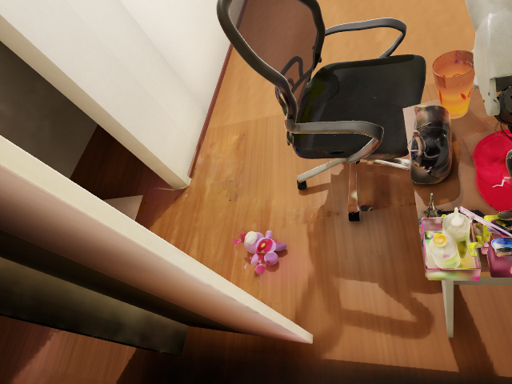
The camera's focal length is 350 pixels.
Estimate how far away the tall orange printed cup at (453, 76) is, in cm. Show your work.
Real size ≈ 15.5 cm
Opposite edges: (451, 51), (457, 118)
Size in pixels = √((457 - 451)² + (118 - 51)²) = 67 px
Distance = focal length · real size / size in pixels = 350 · 15.5 / 67 = 81.0 cm
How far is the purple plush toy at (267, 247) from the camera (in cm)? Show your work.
Real size ≈ 19.0 cm
Opposite edges: (246, 248), (286, 247)
Size in pixels = √((286 - 246)² + (248 - 247)²) = 40 px
Distance = focal length · real size / size in pixels = 350 · 19.0 / 40 = 166.2 cm
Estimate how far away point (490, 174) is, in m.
0.742
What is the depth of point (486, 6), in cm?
64.3
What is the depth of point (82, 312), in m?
1.193
